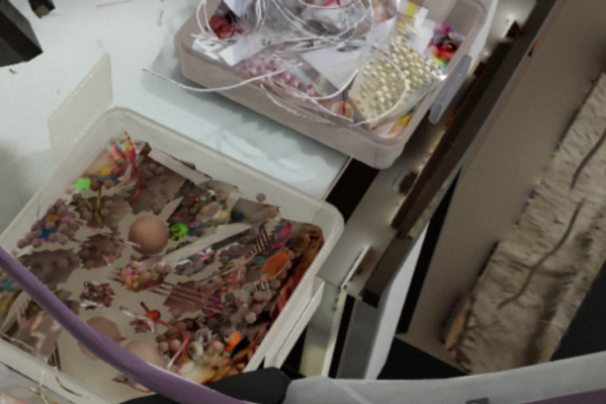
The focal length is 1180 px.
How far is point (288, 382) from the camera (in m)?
0.30
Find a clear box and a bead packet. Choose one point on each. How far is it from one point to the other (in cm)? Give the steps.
Clear box: pixel (57, 403), depth ~ 60.2 cm
Bead packet: pixel (378, 95), depth ~ 71.5 cm
Gap across the image ~ 24.6 cm
Depth gap = 71.5 - 60.2 = 11.3 cm
Straight-line distance = sqrt(gap across the image**2 + depth gap**2) = sqrt(24.6**2 + 11.3**2) = 27.1 cm
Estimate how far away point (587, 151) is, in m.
1.94
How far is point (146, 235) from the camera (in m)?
0.67
